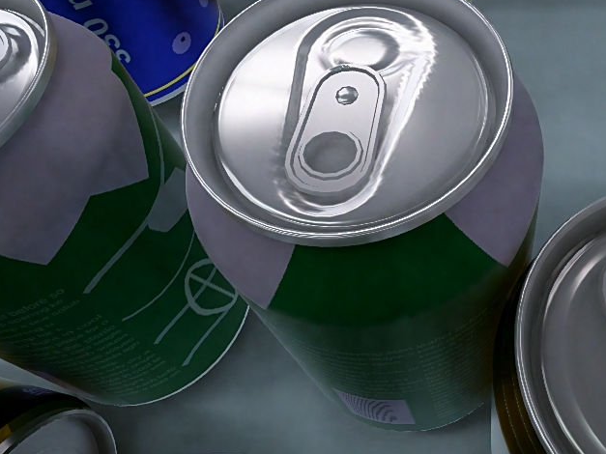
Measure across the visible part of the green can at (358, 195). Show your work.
True span ≈ 5.6 cm
Endpoints: (185, 173), (536, 219)
Apparent span = √((536 − 185)² + (219 − 173)²) = 354 px
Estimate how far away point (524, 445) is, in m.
0.106
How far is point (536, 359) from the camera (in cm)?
10.8
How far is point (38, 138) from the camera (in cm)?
11.7
